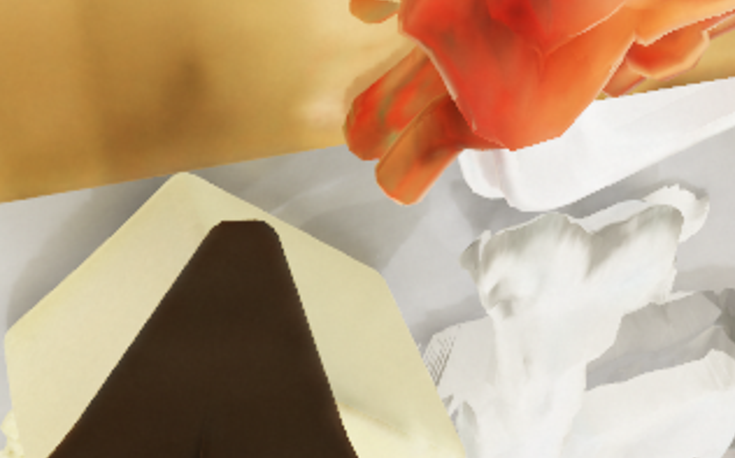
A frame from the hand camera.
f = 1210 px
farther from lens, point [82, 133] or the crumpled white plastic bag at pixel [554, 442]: the crumpled white plastic bag at pixel [554, 442]
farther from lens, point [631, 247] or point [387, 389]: point [631, 247]
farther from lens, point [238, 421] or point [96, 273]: point [96, 273]
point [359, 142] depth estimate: 136 mm
